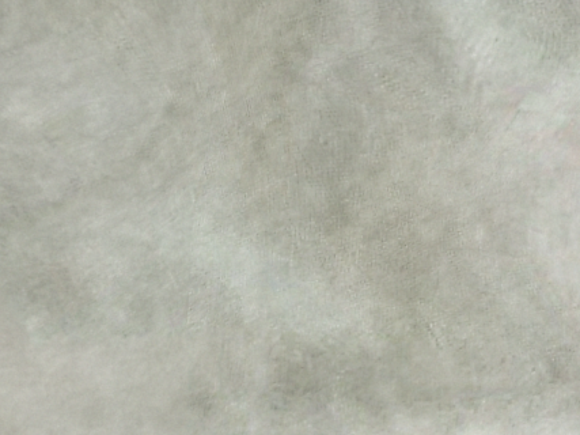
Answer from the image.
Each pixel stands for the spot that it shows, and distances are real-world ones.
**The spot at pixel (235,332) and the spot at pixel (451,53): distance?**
Approximately 6.5 centimeters

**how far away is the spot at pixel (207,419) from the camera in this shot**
Approximately 20.2 centimeters

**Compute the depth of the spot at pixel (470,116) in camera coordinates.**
Approximately 19.3 centimeters

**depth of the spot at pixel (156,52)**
Approximately 18.0 centimeters

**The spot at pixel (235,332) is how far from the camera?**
Approximately 20.1 centimeters

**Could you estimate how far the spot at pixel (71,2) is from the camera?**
Approximately 17.8 centimeters

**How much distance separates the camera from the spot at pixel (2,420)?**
Approximately 18.9 centimeters

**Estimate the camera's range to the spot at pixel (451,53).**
Approximately 19.2 centimeters

